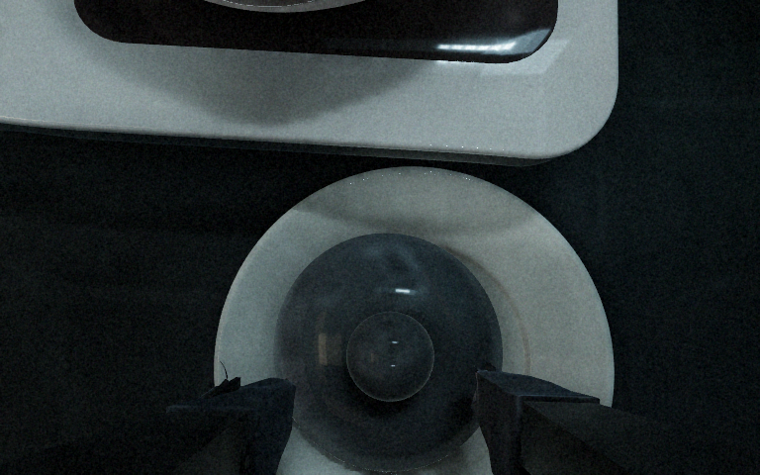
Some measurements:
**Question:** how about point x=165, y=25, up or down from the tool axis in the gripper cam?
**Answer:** Up

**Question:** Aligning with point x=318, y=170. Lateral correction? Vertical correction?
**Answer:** Left 19 mm / up 35 mm

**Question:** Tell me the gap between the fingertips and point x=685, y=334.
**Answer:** 86 mm

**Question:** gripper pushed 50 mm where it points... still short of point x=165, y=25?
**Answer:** No

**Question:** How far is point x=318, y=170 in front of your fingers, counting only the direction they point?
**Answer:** 49 mm

